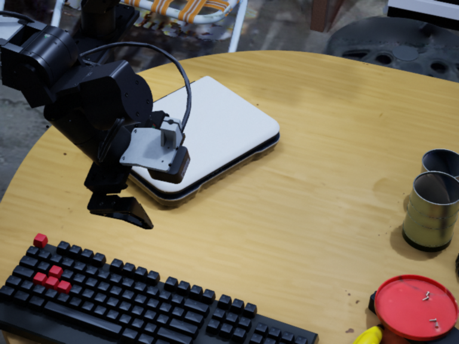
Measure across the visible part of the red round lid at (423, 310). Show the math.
True size ≈ 12.0 cm
Endpoints: (375, 294), (456, 321)
Apparent size = √((456 - 375)² + (321 - 294)²) = 85 px
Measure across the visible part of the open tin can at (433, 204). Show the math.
True size ≈ 12.6 cm
Endpoints: (422, 251), (442, 172)
Apparent size = √((442 - 422)² + (251 - 172)²) = 81 px
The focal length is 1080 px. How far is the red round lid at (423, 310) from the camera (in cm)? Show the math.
Distance from the camera = focal length · true size / apparent size = 1080 · 12.0 / 85 = 152.5 cm
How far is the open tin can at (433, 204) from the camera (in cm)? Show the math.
Distance from the camera = focal length · true size / apparent size = 1080 · 12.6 / 81 = 168.0 cm
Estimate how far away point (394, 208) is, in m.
1.752
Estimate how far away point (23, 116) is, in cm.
306.5
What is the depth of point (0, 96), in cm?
312.9
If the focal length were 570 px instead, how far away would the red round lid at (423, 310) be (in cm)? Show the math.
Distance from the camera = focal length · true size / apparent size = 570 · 12.0 / 85 = 80.5 cm
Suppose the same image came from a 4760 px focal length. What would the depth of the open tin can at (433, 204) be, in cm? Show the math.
Distance from the camera = focal length · true size / apparent size = 4760 · 12.6 / 81 = 740.4 cm
